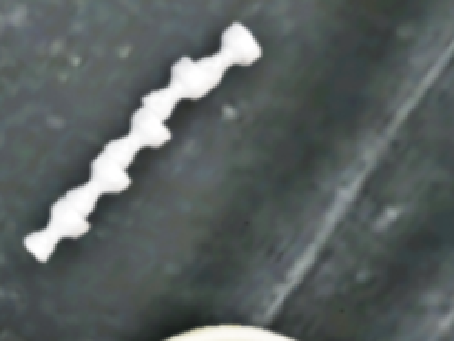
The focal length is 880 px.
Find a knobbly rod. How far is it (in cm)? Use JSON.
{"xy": [237, 39], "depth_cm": 22.4}
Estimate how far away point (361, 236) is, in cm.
23.6
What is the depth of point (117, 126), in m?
0.23
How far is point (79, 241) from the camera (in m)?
0.24
